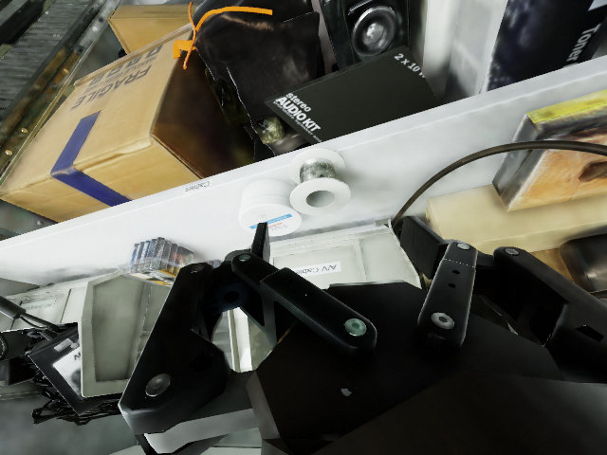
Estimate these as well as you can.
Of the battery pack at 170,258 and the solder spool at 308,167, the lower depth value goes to the solder spool.
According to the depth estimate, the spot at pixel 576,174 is 0.205 m from the camera.
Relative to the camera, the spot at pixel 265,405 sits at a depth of 0.057 m.
